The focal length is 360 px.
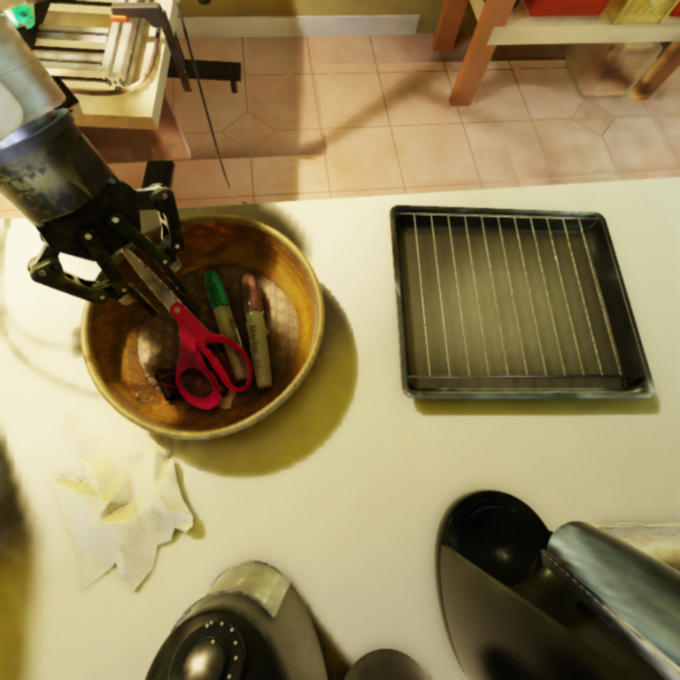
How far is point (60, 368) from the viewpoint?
40.3 cm

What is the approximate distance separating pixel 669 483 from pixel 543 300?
0.248 metres

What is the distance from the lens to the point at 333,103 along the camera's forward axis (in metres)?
1.814

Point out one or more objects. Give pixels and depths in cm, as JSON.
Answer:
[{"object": "black binder clip", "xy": [162, 379], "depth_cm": 38.2}, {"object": "green capped marker", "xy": [225, 328], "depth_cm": 40.4}, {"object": "crumpled whitish sheet", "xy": [119, 464], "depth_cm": 37.1}, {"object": "rack tray", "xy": [636, 376], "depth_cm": 41.7}]

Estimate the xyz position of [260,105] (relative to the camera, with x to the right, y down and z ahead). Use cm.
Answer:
(-39.0, -115.2, 177.6)

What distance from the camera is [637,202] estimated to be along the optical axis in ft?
1.758

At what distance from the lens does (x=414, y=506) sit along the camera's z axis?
38.2 cm

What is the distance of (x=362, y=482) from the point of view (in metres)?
0.387

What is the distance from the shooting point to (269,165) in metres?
1.664

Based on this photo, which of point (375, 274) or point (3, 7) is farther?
point (375, 274)

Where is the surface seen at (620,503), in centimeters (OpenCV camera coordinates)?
(30.9, 18.0, 39.8)

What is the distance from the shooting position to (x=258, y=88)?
5.940ft

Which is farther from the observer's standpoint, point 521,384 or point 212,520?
point 521,384

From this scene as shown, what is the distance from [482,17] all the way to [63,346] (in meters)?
1.958

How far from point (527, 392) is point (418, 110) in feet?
6.223

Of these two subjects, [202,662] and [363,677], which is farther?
[363,677]

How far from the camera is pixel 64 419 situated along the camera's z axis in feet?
1.267

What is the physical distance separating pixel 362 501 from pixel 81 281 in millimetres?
350
